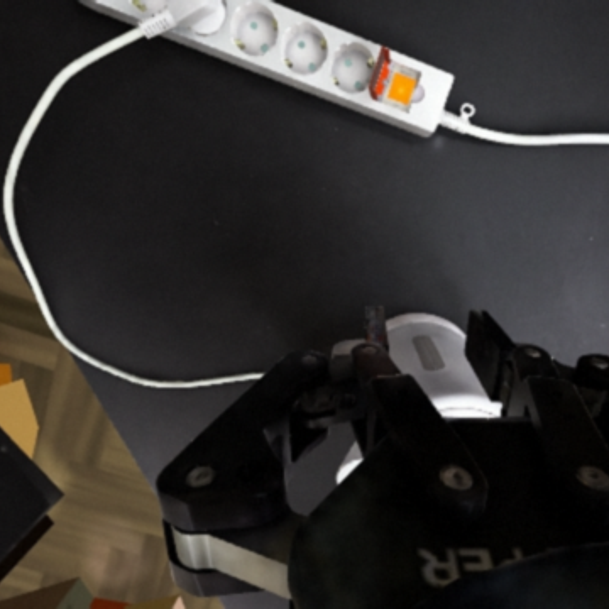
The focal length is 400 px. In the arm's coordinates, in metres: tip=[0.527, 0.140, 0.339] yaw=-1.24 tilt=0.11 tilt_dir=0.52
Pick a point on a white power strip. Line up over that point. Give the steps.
White power strip: pixel (285, 46)
Where the gripper would land: (385, 249)
Error right in the picture ≈ -0.096 m
Error up in the picture ≈ 0.174 m
Picture right, in the arm's axes = (cos(yaw), sin(yaw)) = (cos(-1.24), sin(-1.24)) = (0.325, -0.946)
Picture up, in the arm's axes = (-sin(yaw), cos(yaw)) = (0.946, 0.325)
Move = error right × picture right + error up × picture up = -0.096 × (0.325, -0.946) + 0.174 × (0.946, 0.325) = (0.133, 0.147) m
New position = tip + move = (0.527, 0.140) + (0.133, 0.147) = (0.660, 0.287) m
Distance to move = √(0.133² + 0.147²) = 0.198 m
Lined up before the move (within 0.02 m)? 0.198 ≥ 0.02, so no
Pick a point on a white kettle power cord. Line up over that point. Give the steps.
White kettle power cord: pixel (109, 46)
Where the gripper would land: (385, 249)
Error right in the picture ≈ -0.224 m
Error up in the picture ≈ 0.158 m
Picture right, in the arm's axes = (cos(yaw), sin(yaw)) = (cos(-1.24), sin(-1.24)) = (0.325, -0.946)
Picture up, in the arm's axes = (-sin(yaw), cos(yaw)) = (0.946, 0.325)
Move = error right × picture right + error up × picture up = -0.224 × (0.325, -0.946) + 0.158 × (0.946, 0.325) = (0.077, 0.263) m
New position = tip + move = (0.527, 0.140) + (0.077, 0.263) = (0.604, 0.403) m
Distance to move = √(0.077² + 0.263²) = 0.274 m
Lined up before the move (within 0.02 m)? 0.274 ≥ 0.02, so no
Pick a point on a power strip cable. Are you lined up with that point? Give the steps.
Power strip cable: pixel (477, 131)
Where the gripper would land: (385, 249)
Error right in the picture ≈ 0.078 m
Error up in the picture ≈ 0.113 m
Picture right, in the arm's axes = (cos(yaw), sin(yaw)) = (cos(-1.24), sin(-1.24)) = (0.325, -0.946)
Picture up, in the arm's axes = (-sin(yaw), cos(yaw)) = (0.946, 0.325)
Move = error right × picture right + error up × picture up = 0.078 × (0.325, -0.946) + 0.113 × (0.946, 0.325) = (0.132, -0.037) m
New position = tip + move = (0.527, 0.140) + (0.132, -0.037) = (0.659, 0.103) m
Distance to move = √(0.132² + (-0.037)²) = 0.137 m
Lined up (within 0.02 m)? 0.137 ≥ 0.02, so no
